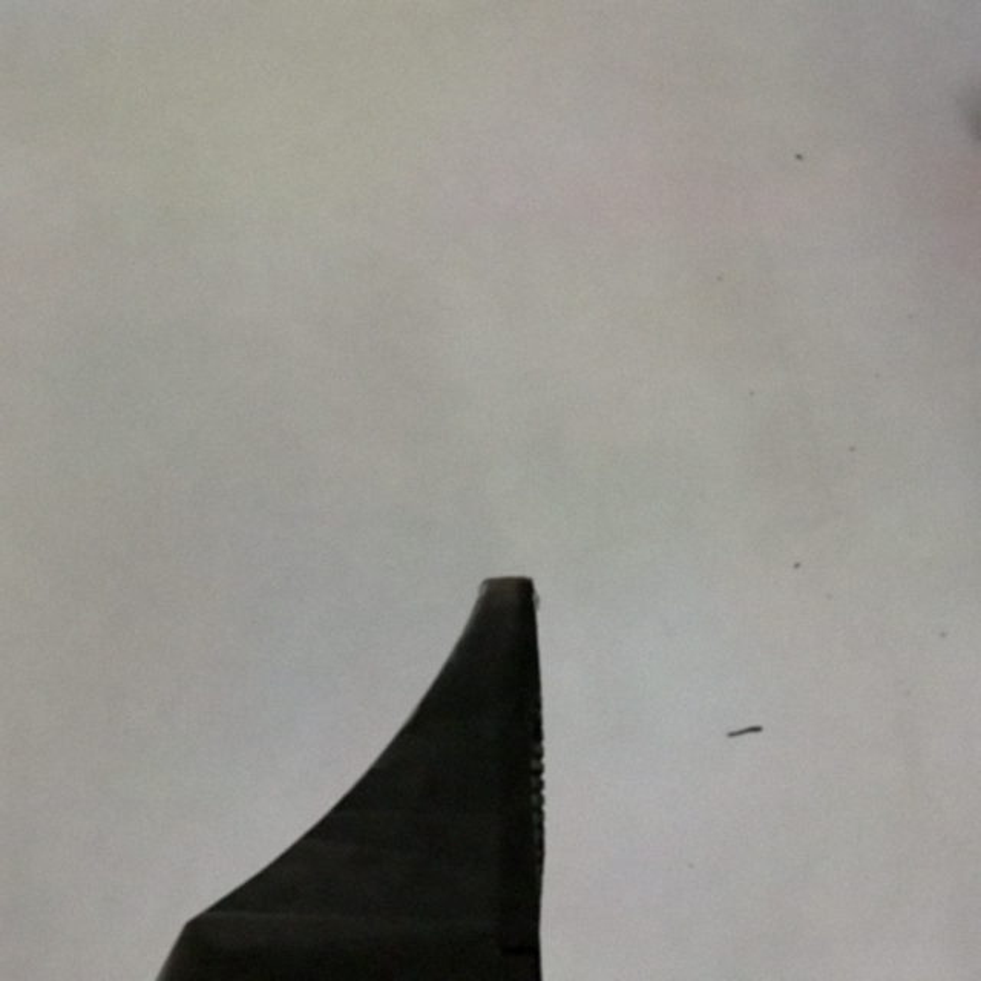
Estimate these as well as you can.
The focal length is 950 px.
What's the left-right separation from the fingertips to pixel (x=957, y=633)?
Right by 14.2 cm
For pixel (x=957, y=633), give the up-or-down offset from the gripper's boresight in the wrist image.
Down by 16.1 cm
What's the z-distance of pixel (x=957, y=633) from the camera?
~39.0 cm
